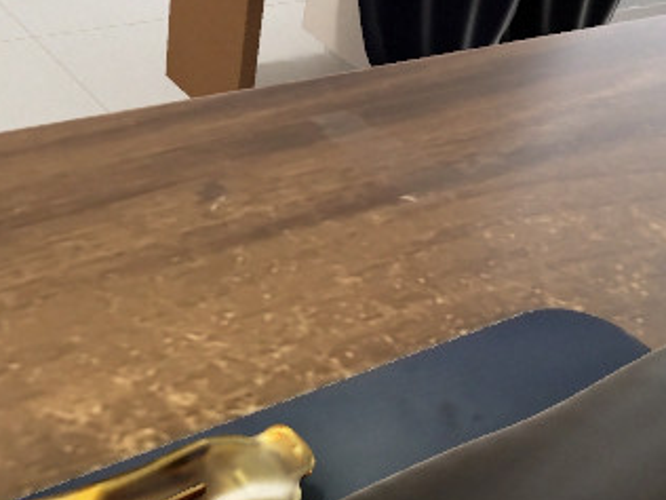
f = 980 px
Estimate the camera's range to the surface at (175, 5). Report lengths in metres.
=> 1.901m
Estimate the camera's range to the surface at (656, 366). Report lengths in metres.
=> 0.188m
Estimate the camera's range to the surface at (226, 26). Report lengths in metres.
=> 1.768m
Estimate the camera's range to the surface at (241, 471). Report lengths in metres.
=> 0.164m
Estimate the camera's range to the surface at (369, 41). Report lengths in metres.
=> 1.615m
Estimate the camera's range to the surface at (517, 452). Report lengths in metres.
=> 0.156m
distance camera the surface at (384, 473)
Report lengths in metres.
=> 0.175m
